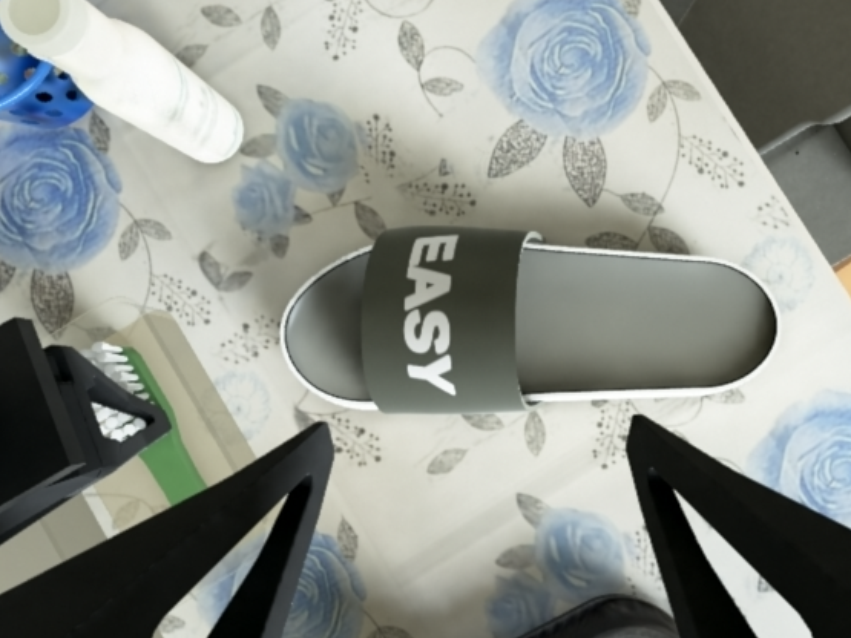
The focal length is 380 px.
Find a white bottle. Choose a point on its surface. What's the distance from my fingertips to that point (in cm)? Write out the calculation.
Where the fingertips would meet: pixel (478, 437), depth ≈ 11.4 cm
White bottle: pixel (172, 105), depth ≈ 19.8 cm
Forward = object depth - fingertip depth = 19.8 - 11.4 = 8.4 cm
Right of the fingertips ≈ -16.0 cm
Down from the fingertips ≈ -14.6 cm
Total distance = sqrt(forward^2 + right^2 + down^2) = sqrt(8.4^2 + (-16.0)^2 + (-14.6)^2) = 23.2 cm
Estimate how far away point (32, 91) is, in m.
0.220
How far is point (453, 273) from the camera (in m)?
0.171
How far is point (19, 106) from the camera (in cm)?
22.3
